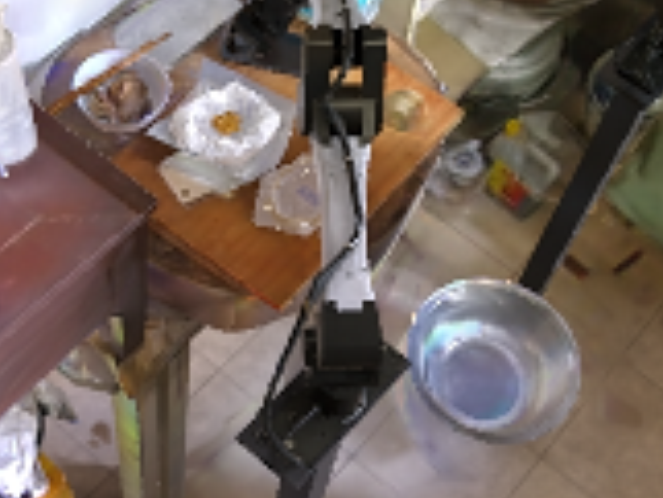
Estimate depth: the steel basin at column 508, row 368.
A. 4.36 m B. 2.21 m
B
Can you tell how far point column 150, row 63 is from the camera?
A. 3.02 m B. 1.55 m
B
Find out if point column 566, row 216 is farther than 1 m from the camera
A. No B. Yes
B
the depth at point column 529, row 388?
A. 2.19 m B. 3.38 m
A
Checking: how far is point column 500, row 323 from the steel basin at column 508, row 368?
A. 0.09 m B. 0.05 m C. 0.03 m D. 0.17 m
A
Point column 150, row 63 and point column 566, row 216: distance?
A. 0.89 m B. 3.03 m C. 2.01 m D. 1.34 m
A
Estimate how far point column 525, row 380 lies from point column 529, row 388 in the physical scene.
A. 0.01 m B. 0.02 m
B
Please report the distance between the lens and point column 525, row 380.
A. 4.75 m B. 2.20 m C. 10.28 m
B
